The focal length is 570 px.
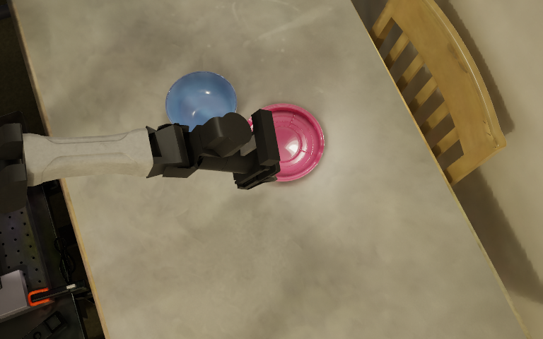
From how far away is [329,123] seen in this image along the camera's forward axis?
1.23 m

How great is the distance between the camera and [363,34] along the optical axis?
1306 mm

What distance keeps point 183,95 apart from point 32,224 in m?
0.41

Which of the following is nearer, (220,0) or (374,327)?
(374,327)

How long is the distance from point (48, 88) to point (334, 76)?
0.64 meters

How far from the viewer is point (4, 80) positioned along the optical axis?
6.961ft

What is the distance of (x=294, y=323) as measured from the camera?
108.9cm

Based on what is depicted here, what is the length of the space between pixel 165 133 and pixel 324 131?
1.416 feet

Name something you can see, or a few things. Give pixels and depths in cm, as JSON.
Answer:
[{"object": "wooden chair", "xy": [417, 18], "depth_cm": 120.3}]

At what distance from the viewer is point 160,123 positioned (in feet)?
4.04

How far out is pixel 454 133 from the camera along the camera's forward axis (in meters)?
1.19

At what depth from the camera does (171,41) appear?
1.30 metres

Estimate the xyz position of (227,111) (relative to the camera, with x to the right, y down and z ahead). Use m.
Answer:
(-0.095, -0.125, 1.224)

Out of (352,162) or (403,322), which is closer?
(403,322)

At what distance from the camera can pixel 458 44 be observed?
1.13 meters

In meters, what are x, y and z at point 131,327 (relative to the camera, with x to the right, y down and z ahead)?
(-0.268, 0.301, 1.088)

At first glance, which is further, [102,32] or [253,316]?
[102,32]

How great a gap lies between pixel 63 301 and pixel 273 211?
0.45 m
